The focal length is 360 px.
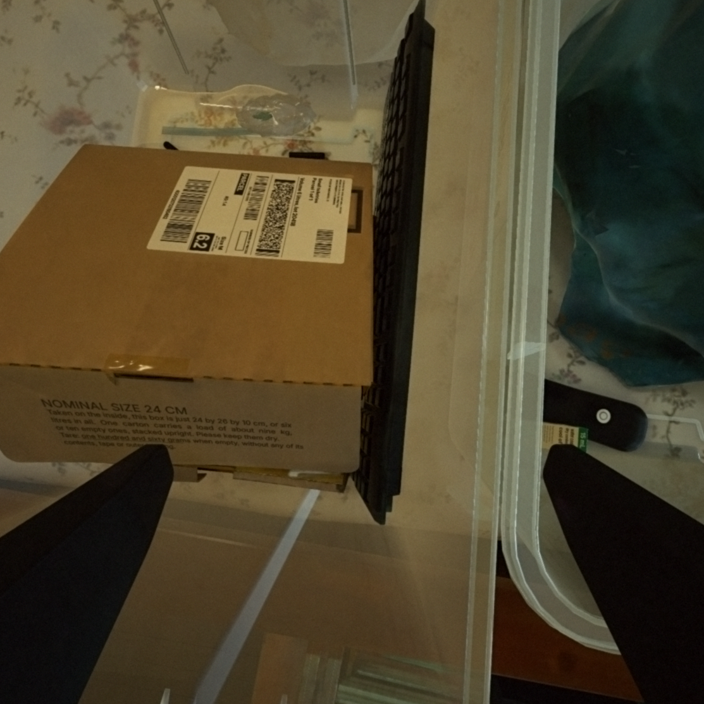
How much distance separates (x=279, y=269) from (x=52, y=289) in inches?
6.19

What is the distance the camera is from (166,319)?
0.245 metres

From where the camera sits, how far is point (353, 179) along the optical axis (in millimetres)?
322

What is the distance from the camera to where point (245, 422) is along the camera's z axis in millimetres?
251

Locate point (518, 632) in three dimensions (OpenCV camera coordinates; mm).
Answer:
(139, 234, 303)

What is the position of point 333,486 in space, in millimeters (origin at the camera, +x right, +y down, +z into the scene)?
(-16, 114, 305)

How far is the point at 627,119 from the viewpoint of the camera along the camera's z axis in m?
0.193

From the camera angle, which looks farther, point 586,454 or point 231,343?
point 231,343

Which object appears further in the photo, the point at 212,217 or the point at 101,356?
the point at 212,217

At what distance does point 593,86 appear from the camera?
0.697 feet

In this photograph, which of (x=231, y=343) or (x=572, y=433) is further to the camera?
(x=572, y=433)

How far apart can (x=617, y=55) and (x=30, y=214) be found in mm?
420

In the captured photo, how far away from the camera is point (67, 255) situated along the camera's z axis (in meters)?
0.265

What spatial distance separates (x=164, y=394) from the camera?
0.237 metres

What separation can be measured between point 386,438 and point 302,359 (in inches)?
3.82

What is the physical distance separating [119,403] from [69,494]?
0.209 meters

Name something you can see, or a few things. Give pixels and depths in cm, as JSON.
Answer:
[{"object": "brown box", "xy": [265, 231], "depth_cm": 28.6}]

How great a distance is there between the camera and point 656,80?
17.1cm
